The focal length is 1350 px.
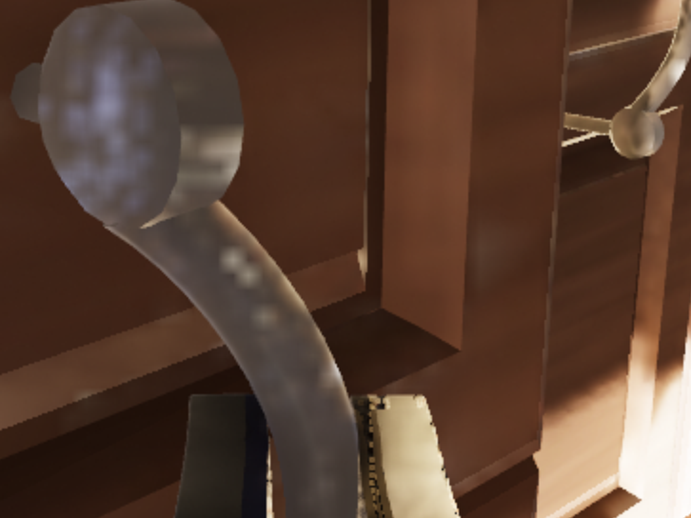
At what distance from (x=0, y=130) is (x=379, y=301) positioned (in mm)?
66

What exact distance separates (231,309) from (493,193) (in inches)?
2.42

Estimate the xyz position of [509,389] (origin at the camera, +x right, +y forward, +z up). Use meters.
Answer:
(0.021, 0.173, -0.017)

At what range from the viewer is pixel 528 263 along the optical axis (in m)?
0.170

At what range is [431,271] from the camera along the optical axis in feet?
0.526

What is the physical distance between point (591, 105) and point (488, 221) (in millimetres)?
342

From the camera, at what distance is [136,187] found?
0.319 feet

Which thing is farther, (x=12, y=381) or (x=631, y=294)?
(x=631, y=294)

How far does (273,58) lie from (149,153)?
3.7cm

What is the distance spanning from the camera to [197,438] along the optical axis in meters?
0.115

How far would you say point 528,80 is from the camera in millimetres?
161

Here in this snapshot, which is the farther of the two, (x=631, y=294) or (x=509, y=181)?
(x=631, y=294)

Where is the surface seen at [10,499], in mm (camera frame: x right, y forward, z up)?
(-30, 121, -22)

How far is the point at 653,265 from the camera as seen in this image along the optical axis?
0.566m

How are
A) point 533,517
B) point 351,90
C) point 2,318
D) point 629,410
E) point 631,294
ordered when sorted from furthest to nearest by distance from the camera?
point 629,410
point 631,294
point 533,517
point 351,90
point 2,318

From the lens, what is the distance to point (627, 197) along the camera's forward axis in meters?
0.531

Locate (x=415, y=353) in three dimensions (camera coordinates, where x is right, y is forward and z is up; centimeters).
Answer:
(0.8, 15.9, -1.1)

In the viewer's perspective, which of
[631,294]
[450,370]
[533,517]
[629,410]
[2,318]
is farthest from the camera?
[629,410]

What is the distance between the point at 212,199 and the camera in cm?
10.2

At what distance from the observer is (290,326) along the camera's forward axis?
0.108 m

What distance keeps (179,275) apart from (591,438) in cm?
46.9

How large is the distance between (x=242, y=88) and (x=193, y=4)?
10mm
